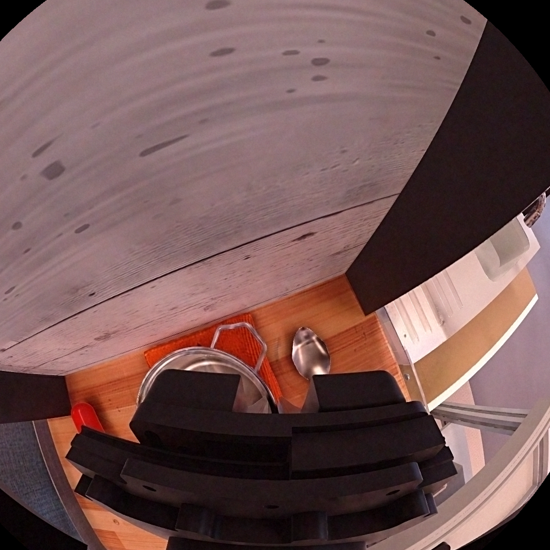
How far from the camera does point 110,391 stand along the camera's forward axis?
0.581 feet

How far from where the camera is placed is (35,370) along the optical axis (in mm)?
129

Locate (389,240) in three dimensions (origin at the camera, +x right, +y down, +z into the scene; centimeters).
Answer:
(7.1, -2.1, 13.6)

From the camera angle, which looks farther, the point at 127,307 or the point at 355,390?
the point at 127,307

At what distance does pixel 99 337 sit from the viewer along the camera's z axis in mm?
124

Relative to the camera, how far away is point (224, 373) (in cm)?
4.9

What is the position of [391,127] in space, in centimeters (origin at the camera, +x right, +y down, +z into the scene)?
(3.9, -4.9, 6.4)

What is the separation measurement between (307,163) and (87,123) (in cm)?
6.0

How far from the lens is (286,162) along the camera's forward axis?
0.213 feet

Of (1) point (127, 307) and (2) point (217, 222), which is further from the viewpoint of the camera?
(1) point (127, 307)

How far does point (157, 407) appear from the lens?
0.037 m

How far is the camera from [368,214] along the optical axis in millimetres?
121

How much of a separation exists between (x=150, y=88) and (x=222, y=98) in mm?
15

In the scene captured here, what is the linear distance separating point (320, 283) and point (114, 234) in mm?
183

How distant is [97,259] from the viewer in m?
0.065

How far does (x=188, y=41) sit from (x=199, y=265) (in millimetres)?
85

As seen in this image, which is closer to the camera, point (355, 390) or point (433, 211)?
point (355, 390)
